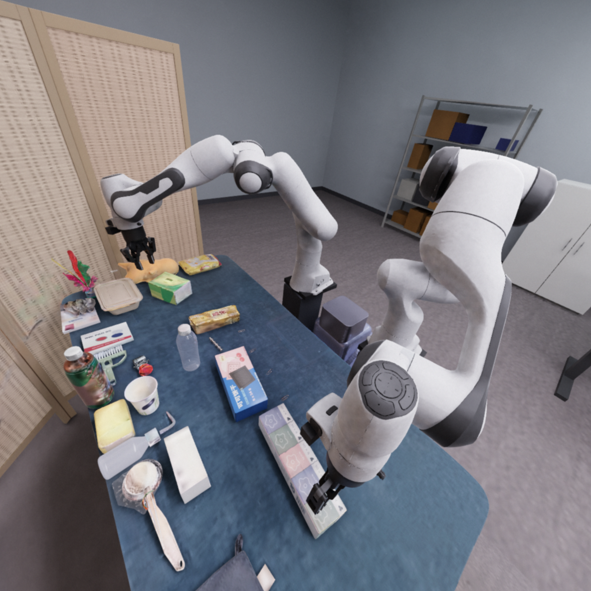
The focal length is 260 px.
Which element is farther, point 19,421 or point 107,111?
point 19,421

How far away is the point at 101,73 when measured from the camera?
38.45 inches

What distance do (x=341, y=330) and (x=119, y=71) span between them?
53.88 inches

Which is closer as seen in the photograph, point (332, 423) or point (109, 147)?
point (332, 423)

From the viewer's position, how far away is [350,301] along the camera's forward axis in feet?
3.906

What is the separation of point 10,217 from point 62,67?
564mm

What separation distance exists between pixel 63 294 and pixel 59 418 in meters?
0.715

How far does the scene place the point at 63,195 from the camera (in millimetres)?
1061

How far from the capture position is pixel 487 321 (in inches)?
13.69

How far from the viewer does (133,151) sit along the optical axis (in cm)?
117.1

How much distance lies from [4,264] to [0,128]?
0.472 meters

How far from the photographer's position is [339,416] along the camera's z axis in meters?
0.355

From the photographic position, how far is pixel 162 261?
116.9 cm

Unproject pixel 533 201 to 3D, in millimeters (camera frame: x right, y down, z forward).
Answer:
(395, -157, 409)

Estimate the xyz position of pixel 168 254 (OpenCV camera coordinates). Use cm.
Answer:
(-74.9, -24.8, 155.1)

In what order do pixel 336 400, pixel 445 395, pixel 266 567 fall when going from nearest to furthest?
pixel 445 395 < pixel 336 400 < pixel 266 567

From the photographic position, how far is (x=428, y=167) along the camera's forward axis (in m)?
0.472
